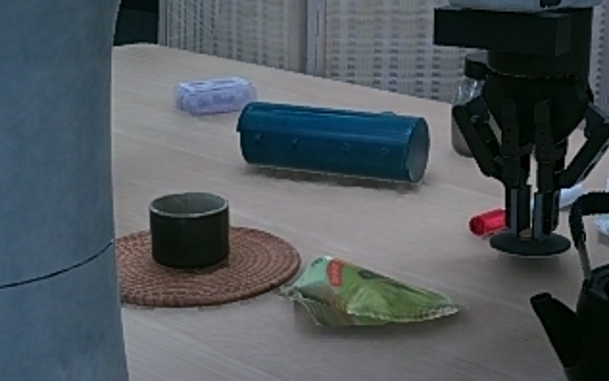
Which is the closer of the two, the cup near (173, 222) or the purple box near (229, 97)? -> the cup
Which is the closer of the two, pixel (387, 141) or the green snack bag near (352, 304)? -> the green snack bag near (352, 304)
Which is the closer of the two, the teal cylinder near (341, 137) or the black kettle lid near (558, 245)? -> the black kettle lid
Which is the closer of the two, pixel (206, 183) or pixel (477, 122)? -> pixel (477, 122)
Which is the closer of the two, pixel (400, 278) or pixel (485, 181)? -> pixel (400, 278)
